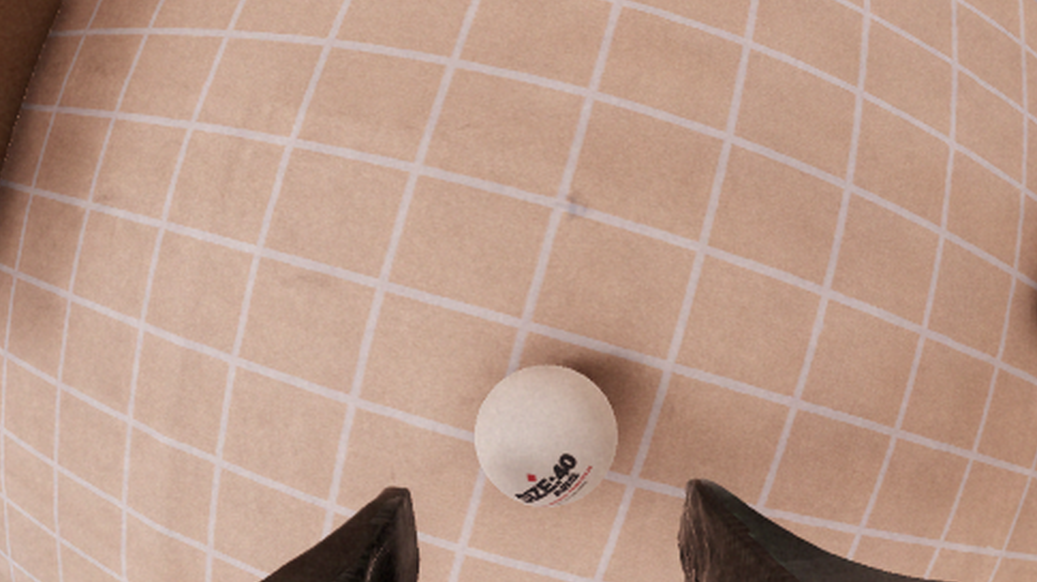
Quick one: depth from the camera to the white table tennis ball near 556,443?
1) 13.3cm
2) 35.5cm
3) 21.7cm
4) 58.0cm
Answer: 1
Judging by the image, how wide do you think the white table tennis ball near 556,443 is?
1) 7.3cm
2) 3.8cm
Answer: 2
